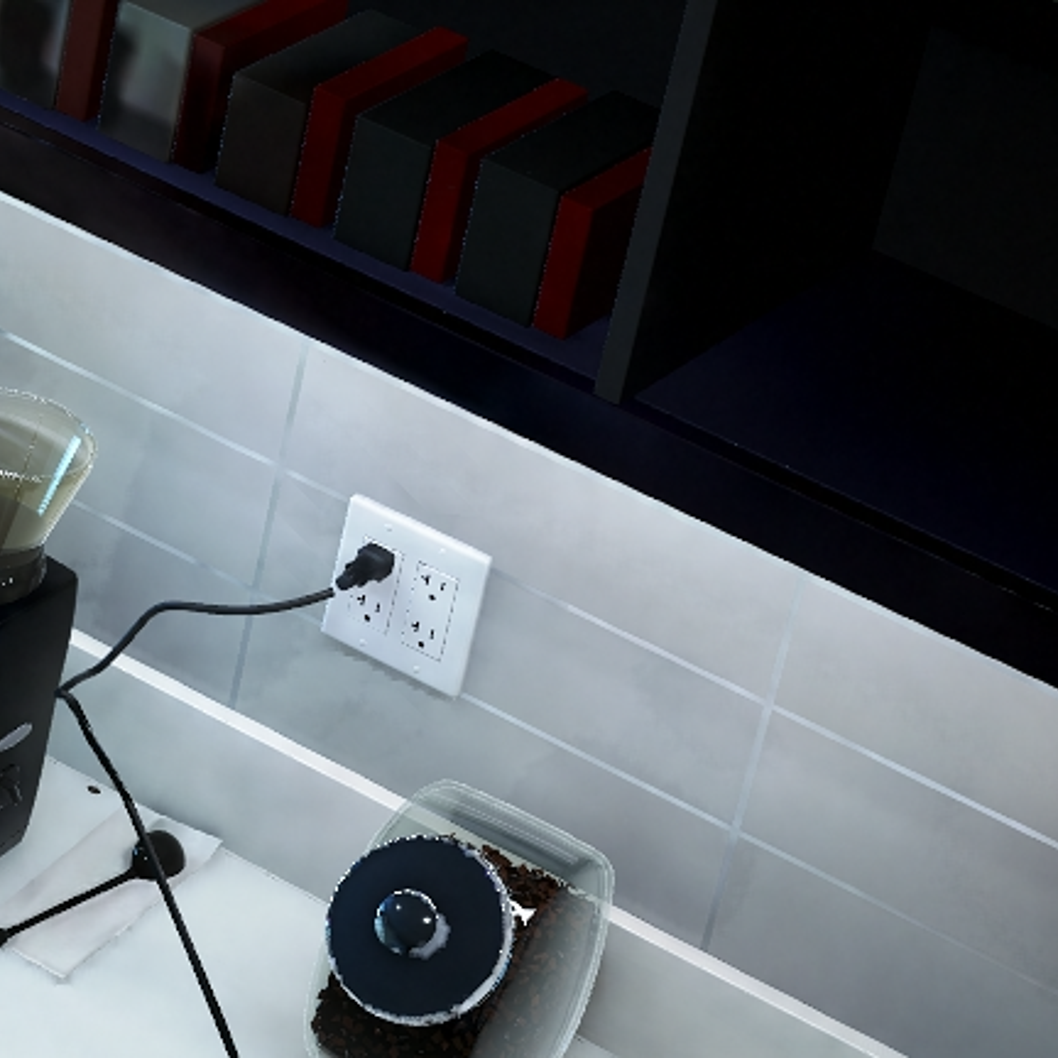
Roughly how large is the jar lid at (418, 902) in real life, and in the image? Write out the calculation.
Real size: about 12.8 cm
Edge pixels: (418, 835), (418, 1026)
Size in the image = 1026 - 835 = 191 px
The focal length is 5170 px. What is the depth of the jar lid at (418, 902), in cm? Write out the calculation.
Depth = focal length * real size / size in the image = 5170 * 12.8 / 191 = 346.5 cm
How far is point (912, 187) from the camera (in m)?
3.28
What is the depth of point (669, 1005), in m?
3.60
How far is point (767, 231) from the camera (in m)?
3.15
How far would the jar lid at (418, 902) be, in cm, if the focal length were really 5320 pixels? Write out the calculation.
Depth = focal length * real size / size in the image = 5320 * 12.8 / 191 = 356.5 cm
